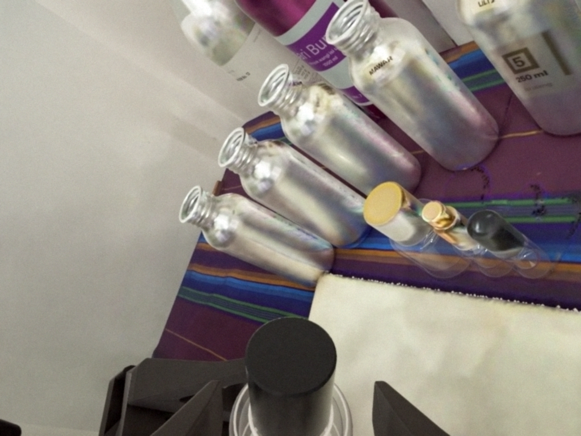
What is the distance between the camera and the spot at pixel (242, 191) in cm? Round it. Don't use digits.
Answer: Sixty-three centimetres.
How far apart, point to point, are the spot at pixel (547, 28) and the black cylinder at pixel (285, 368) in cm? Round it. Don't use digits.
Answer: Twenty-two centimetres.
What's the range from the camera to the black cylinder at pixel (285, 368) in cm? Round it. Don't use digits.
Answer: Eleven centimetres.
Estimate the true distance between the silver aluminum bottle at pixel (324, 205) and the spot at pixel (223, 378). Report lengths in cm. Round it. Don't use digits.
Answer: Twenty-one centimetres.
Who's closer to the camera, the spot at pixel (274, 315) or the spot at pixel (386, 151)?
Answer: The spot at pixel (386, 151).
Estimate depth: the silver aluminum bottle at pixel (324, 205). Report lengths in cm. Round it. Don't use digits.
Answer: Thirty-four centimetres.
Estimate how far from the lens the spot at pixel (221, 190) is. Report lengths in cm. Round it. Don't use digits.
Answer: Seventy centimetres.
